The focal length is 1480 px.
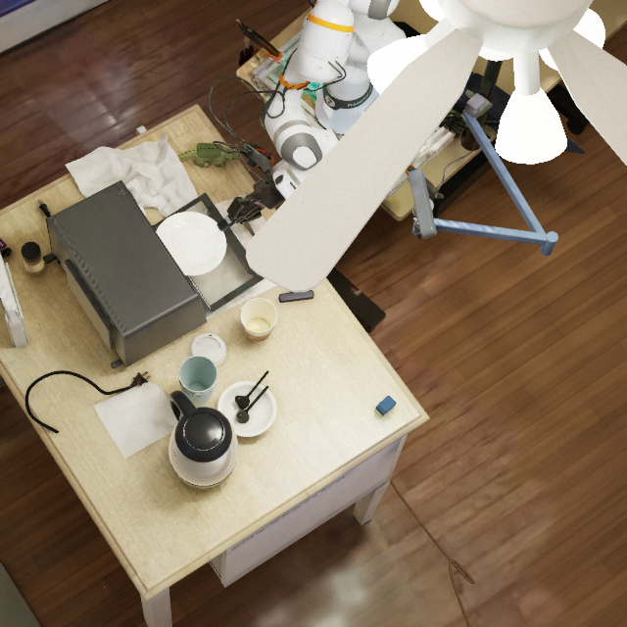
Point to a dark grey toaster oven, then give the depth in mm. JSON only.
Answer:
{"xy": [120, 250], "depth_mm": 3432}

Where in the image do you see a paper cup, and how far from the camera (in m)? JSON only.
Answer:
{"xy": [252, 318], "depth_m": 3.595}

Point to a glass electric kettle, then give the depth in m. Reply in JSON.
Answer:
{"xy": [207, 447], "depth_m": 3.241}

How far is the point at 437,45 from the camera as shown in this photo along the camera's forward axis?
7.449 feet

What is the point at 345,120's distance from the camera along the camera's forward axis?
378.6 centimetres

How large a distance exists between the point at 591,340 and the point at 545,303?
0.609ft

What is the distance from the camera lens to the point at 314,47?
10.492ft

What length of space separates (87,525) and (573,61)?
248.7 centimetres

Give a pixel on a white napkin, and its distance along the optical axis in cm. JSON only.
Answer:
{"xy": [141, 415], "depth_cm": 349.2}

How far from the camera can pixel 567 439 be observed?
14.778 feet

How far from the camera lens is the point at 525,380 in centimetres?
457.1

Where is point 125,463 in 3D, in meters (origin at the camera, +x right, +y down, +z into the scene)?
(-0.437, 0.350, 3.445)

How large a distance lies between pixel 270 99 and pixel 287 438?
0.797 meters

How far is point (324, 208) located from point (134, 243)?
4.502ft

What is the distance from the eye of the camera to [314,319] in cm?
362.2

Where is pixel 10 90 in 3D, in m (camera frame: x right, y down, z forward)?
(-0.994, -0.731, 4.845)

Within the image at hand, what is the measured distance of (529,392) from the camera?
4.556 metres

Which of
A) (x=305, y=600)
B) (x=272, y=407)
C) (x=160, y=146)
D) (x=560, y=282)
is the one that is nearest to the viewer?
(x=272, y=407)

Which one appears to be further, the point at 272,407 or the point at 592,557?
the point at 592,557

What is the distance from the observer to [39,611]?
417.9cm
